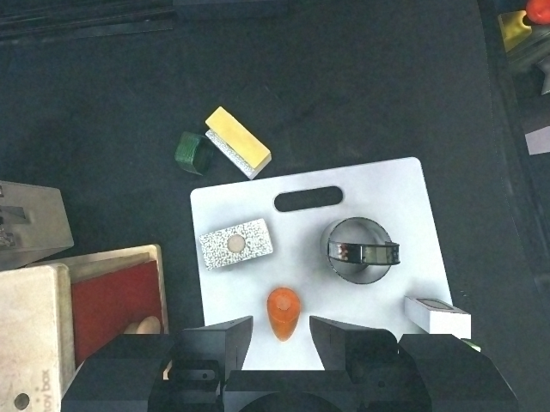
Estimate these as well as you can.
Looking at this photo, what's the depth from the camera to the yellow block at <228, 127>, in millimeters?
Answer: Estimated at 205 mm.
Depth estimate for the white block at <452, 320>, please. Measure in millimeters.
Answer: 174 mm or so.
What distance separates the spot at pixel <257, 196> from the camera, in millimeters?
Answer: The depth is 225 mm.
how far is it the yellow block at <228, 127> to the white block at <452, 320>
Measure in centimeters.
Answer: I'd say 28.4 cm.
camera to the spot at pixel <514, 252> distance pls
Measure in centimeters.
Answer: Estimated at 22.2 cm.
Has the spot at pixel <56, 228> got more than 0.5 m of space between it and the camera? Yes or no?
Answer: no
